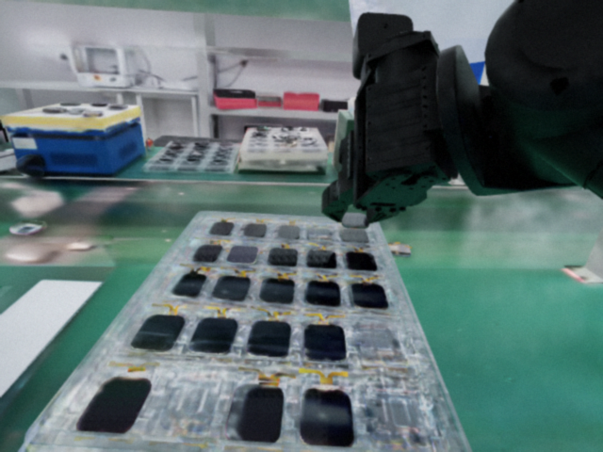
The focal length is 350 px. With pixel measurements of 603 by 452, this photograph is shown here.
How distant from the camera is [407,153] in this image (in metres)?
0.21

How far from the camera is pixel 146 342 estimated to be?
0.977 feet

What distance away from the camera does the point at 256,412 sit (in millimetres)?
243

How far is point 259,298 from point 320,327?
73 mm

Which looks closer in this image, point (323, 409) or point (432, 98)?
point (432, 98)

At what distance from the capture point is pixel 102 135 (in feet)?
2.71

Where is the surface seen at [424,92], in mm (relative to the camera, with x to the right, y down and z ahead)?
(71, -77, 203)

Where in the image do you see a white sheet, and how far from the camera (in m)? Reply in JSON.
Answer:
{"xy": [64, 298], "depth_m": 0.437}

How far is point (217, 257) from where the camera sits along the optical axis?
43.1 cm

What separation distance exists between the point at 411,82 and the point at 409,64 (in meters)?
0.01

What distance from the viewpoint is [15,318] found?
15.80 inches

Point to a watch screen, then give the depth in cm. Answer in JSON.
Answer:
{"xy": [354, 220], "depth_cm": 47.8}

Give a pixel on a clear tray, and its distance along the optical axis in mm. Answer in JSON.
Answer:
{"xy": [400, 364], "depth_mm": 290}

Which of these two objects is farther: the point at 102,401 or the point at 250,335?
the point at 250,335

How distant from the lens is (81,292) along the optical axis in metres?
0.45

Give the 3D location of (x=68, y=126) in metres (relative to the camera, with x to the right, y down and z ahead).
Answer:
(-0.532, -0.227, 0.806)

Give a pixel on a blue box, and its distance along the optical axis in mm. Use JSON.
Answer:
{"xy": [40, 150], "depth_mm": 836}

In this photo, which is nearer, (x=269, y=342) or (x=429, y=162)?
(x=429, y=162)

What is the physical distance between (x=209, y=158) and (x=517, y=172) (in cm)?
91.1

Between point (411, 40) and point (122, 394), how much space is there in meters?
0.31

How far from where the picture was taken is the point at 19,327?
0.39m
